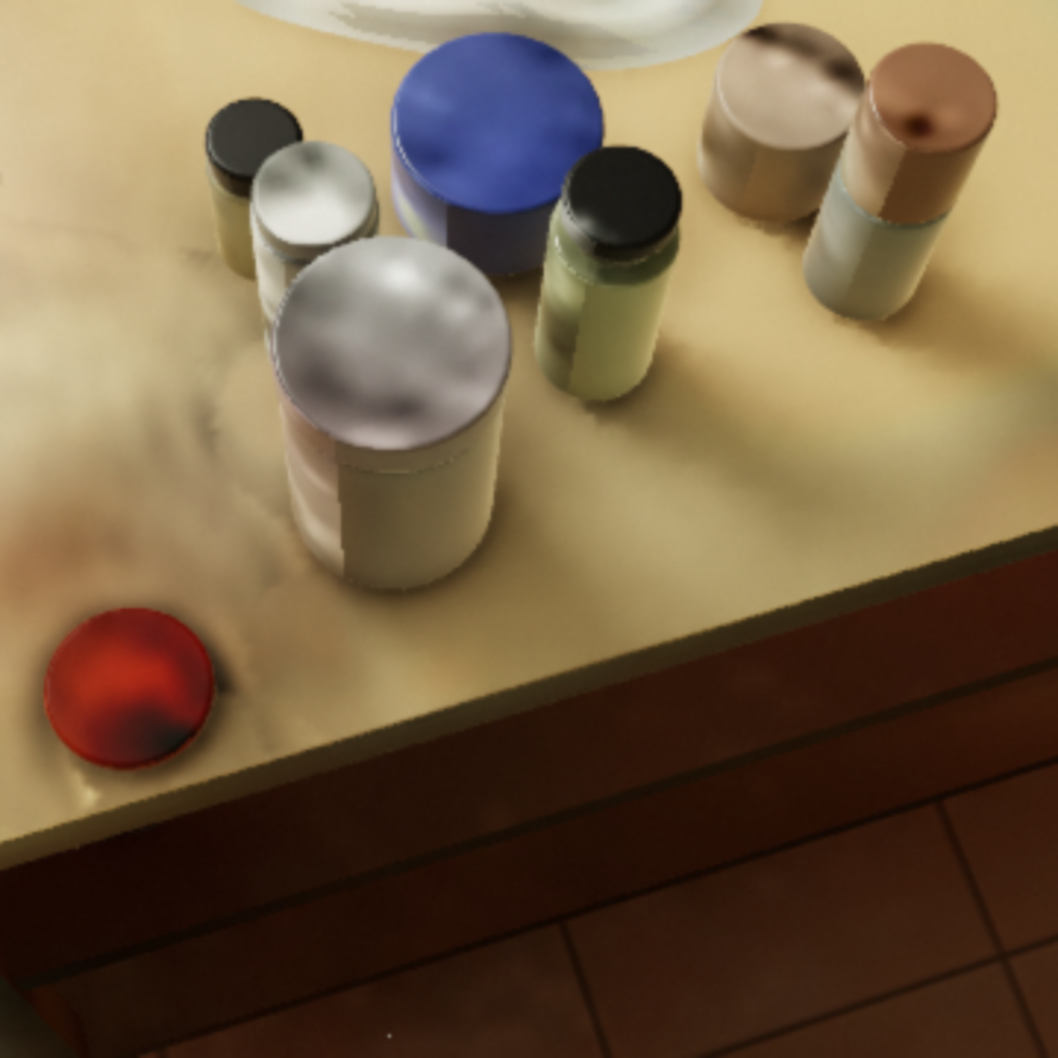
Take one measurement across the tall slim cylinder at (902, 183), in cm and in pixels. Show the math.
Real span ≈ 5.5 cm
Edge pixels: (838, 158), (954, 205)
Span in pixels = √((954 − 838)² + (205 − 158)²) = 125 px
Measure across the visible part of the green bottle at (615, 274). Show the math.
Real span ≈ 5.3 cm
Edge pixels: (546, 261), (669, 285)
Span in pixels = √((669 − 546)² + (285 − 261)²) = 125 px
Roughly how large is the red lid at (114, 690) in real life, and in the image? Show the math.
Real span ≈ 7.3 cm
Edge pixels: (44, 690), (214, 690)
Span in pixels = 214 − 44 = 170 px
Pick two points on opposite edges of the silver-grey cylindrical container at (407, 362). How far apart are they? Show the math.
Real span ≈ 8.6 cm
Edge pixels: (282, 412), (502, 412)
Span in pixels = 502 − 282 = 220 px
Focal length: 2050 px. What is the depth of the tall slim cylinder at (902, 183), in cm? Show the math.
Distance from the camera = focal length × real span ÷ span in pixels = 2050 × 5.5 ÷ 125 = 90.2 cm
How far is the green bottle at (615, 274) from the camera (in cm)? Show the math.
Distance from the camera = focal length × real span ÷ span in pixels = 2050 × 5.3 ÷ 125 = 86.9 cm
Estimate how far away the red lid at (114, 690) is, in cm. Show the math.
Distance from the camera = focal length × real span ÷ span in pixels = 2050 × 7.3 ÷ 170 = 88.0 cm
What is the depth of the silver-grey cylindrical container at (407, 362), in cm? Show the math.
Distance from the camera = focal length × real span ÷ span in pixels = 2050 × 8.6 ÷ 220 = 80.1 cm
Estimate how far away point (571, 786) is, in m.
1.29
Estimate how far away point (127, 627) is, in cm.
90.0
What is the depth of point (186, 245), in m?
0.98
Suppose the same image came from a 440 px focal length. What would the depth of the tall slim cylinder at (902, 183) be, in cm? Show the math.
Distance from the camera = focal length × real span ÷ span in pixels = 440 × 5.5 ÷ 125 = 19.4 cm
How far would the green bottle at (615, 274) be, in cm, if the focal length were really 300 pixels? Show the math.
Distance from the camera = focal length × real span ÷ span in pixels = 300 × 5.3 ÷ 125 = 12.7 cm
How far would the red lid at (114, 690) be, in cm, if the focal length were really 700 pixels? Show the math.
Distance from the camera = focal length × real span ÷ span in pixels = 700 × 7.3 ÷ 170 = 30.1 cm
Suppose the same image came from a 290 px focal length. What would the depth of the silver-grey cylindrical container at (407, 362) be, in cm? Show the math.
Distance from the camera = focal length × real span ÷ span in pixels = 290 × 8.6 ÷ 220 = 11.3 cm
